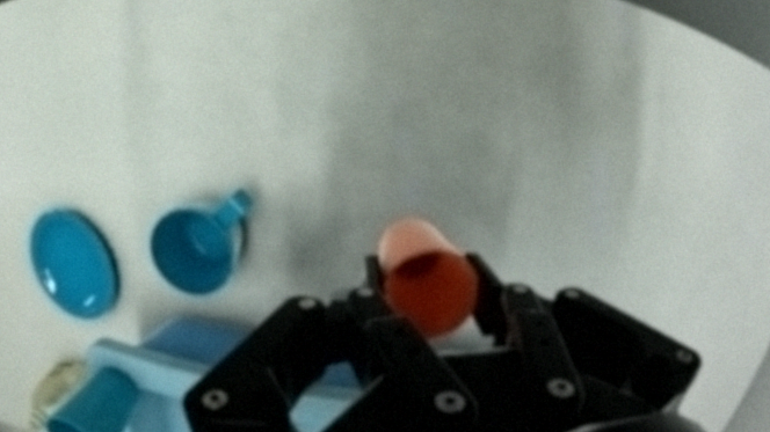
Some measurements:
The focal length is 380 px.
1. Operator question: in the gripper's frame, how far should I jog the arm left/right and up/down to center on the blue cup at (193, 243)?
5.6 inches to the left and 0.7 inches down
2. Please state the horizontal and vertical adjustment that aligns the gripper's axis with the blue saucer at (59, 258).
10.9 inches to the left and 1.4 inches down
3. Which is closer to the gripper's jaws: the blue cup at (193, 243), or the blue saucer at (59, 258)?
the blue cup
